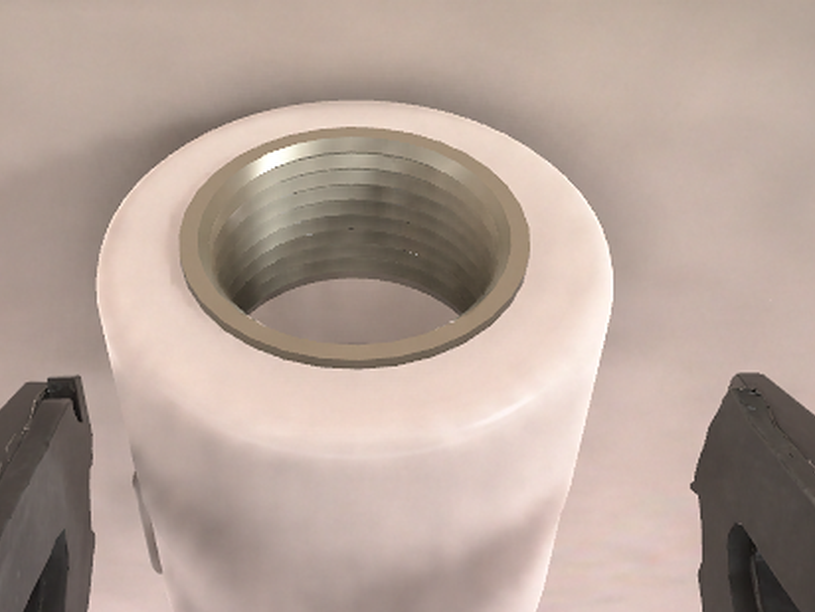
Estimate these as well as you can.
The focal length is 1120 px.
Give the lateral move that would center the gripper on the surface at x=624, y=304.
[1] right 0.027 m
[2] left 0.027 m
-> 1
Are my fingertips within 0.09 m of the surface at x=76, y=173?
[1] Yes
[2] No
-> 1
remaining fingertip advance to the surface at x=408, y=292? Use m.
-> 0.010 m
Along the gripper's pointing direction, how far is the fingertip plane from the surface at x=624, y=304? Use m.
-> 0.021 m
